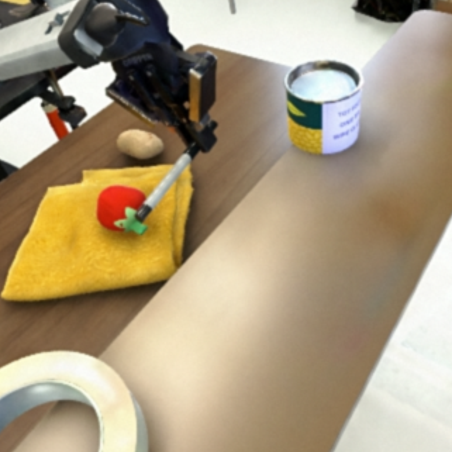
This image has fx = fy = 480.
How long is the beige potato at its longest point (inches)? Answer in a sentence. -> The longest side of the beige potato is approximately 2.3 in.
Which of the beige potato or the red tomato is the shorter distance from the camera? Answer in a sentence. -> Comparing the beige potato with the red tomato, the nearer to the camera is the red tomato.
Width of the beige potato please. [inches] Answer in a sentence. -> Edge to edge, the beige potato spans 1.5 in.
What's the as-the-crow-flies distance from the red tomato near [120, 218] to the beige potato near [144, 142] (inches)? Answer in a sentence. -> The red tomato near [120, 218] and the beige potato near [144, 142] sit about 6.2 in from each other.
